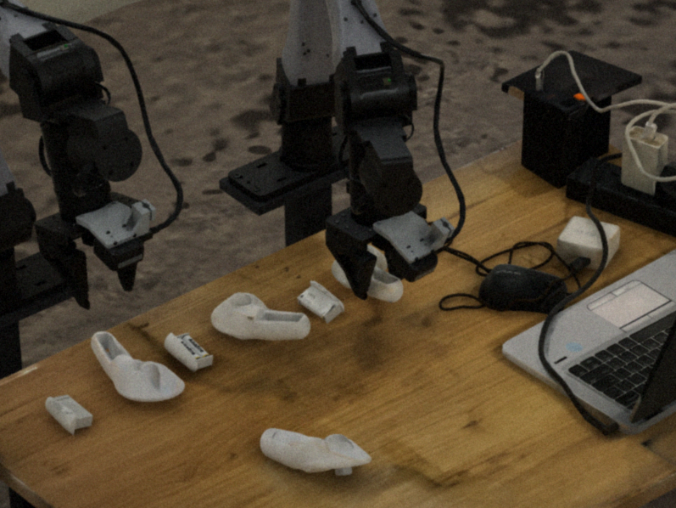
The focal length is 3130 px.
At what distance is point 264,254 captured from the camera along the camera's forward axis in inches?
159.21

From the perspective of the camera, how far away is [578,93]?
3.782 meters

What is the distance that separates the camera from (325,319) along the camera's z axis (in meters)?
3.562

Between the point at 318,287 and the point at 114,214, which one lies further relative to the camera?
the point at 318,287

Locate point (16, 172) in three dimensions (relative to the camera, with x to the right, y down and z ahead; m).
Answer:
(-0.433, -0.110, 4.214)

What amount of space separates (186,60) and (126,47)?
0.096 metres

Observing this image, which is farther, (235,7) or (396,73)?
(235,7)

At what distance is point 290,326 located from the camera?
3.487 metres

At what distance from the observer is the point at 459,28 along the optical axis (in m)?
4.531

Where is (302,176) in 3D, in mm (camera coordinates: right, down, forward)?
(-43, -94, 3788)

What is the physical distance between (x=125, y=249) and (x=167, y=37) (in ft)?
4.299

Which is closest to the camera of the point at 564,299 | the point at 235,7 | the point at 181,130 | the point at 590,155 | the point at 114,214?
the point at 114,214

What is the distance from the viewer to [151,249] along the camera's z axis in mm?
4056

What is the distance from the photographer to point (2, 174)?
3.486 meters

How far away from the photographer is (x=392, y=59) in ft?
11.272

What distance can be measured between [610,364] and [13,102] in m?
1.217

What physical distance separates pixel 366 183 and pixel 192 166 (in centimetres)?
83.6
